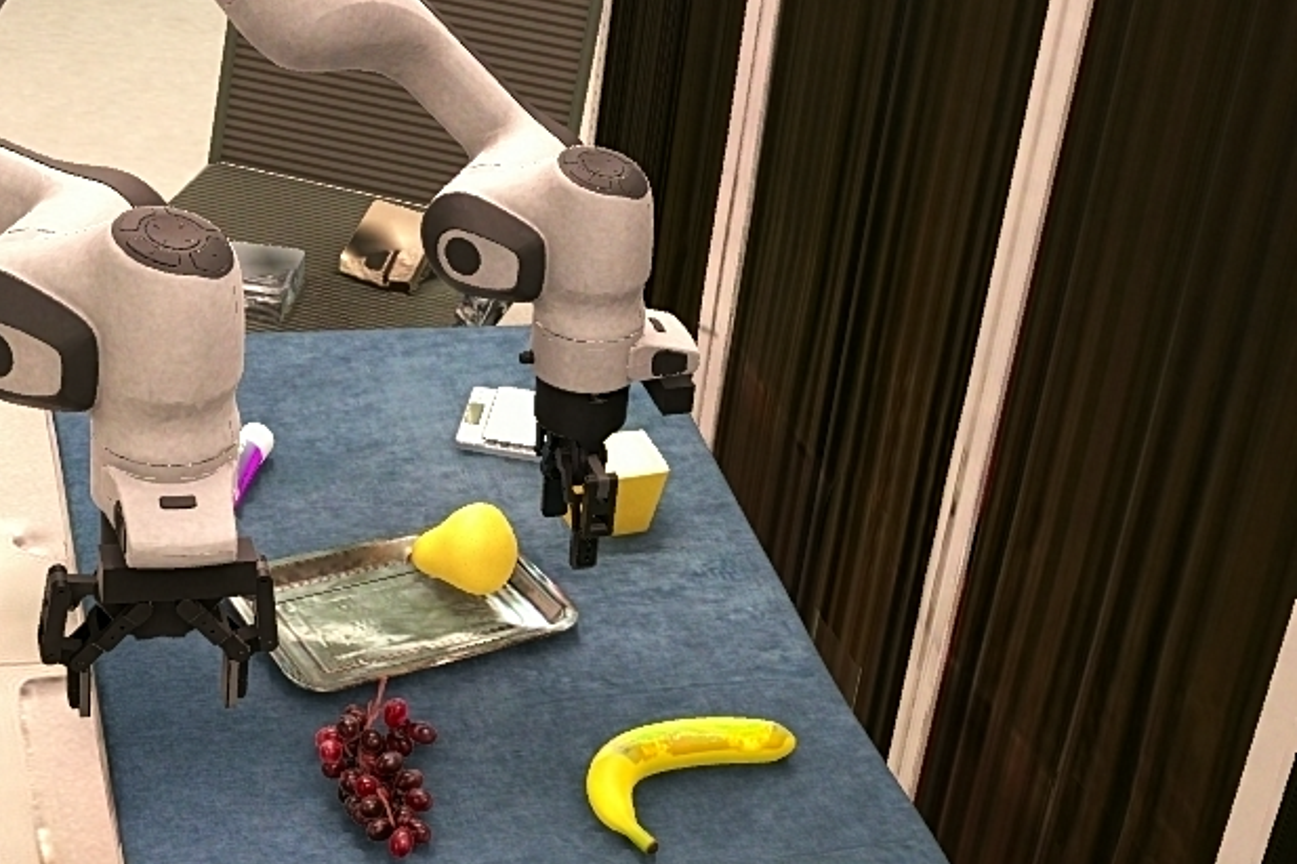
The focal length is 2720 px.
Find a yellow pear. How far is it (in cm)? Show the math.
Location: (463, 556)
Opposite edges: (449, 584), (489, 504)
Apparent size = √((489 - 449)² + (584 - 504)²) = 89 px
True size ≈ 7.7 cm
Depth = focal length · true size / apparent size = 2720 · 7.7 / 89 = 235.3 cm
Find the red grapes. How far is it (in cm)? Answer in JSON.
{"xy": [368, 753], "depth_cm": 212.8}
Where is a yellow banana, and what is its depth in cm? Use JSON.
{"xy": [608, 785], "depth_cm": 211.1}
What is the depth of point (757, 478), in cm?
288.0
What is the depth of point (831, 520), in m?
2.716
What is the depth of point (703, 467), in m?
2.580
